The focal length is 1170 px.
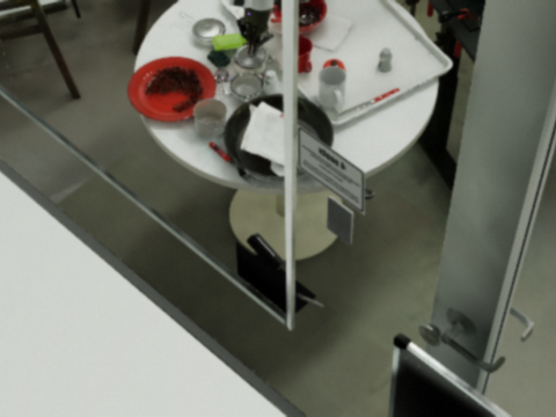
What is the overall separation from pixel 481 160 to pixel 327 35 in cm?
144.2

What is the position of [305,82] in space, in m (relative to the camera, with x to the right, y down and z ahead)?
(0.081, -0.374, 3.492)

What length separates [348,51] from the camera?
3.57 meters

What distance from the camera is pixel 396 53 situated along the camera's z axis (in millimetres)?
3561

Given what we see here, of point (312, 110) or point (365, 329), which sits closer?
point (312, 110)

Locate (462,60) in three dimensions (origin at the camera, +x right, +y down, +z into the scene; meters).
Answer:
(0.716, -0.572, 4.551)

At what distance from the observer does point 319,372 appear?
3.73 m

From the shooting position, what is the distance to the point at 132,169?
4.24 meters

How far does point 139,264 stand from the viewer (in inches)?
156.98

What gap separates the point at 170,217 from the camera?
4107 mm

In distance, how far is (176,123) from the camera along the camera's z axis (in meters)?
3.41

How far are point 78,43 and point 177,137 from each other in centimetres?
141.8

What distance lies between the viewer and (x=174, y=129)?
3.39m

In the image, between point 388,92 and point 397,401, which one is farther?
point 388,92

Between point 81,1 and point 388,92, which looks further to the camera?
point 81,1

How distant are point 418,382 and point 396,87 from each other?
1005 mm

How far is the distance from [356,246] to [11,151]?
1316 mm
